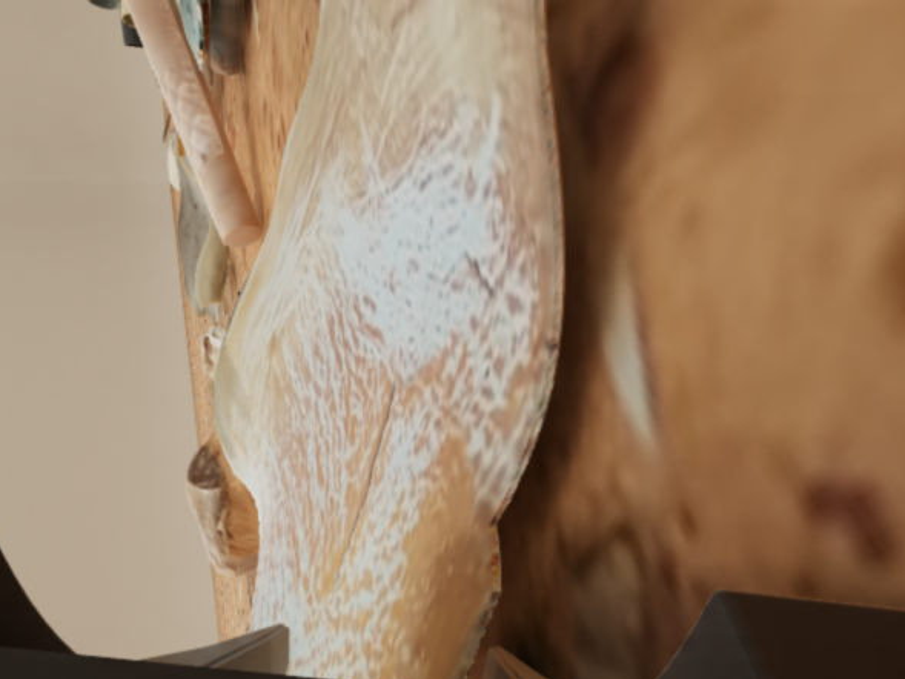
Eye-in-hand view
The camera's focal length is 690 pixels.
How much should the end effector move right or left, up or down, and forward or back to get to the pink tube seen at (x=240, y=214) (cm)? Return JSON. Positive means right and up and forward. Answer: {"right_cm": -14.2, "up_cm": 0.4, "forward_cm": 34.3}
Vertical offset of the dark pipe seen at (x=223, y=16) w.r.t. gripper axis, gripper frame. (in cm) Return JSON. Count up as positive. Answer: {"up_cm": 12.0}
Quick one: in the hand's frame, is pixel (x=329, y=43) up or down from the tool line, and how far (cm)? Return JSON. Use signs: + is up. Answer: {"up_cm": 11.7}
